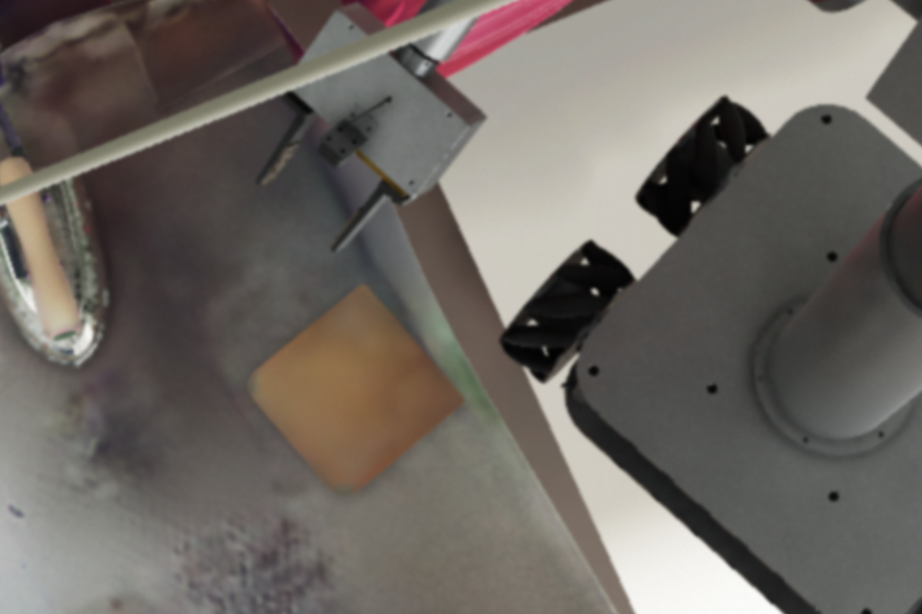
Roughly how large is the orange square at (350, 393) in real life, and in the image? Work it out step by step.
Real span ≈ 15.6 cm
Endpoints: (291, 443), (414, 341)
Span in the image = √((414 − 291)² + (443 − 341)²) = 160 px
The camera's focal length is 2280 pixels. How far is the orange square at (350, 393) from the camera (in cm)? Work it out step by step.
Distance from the camera = focal length × real span ÷ span in the image = 2280 × 15.6 ÷ 160 = 222.3 cm
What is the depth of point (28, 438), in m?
2.190
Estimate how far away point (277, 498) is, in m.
2.184
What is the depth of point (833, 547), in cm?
263.6
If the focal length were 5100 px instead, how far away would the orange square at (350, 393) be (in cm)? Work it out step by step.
Distance from the camera = focal length × real span ÷ span in the image = 5100 × 15.6 ÷ 160 = 497.2 cm
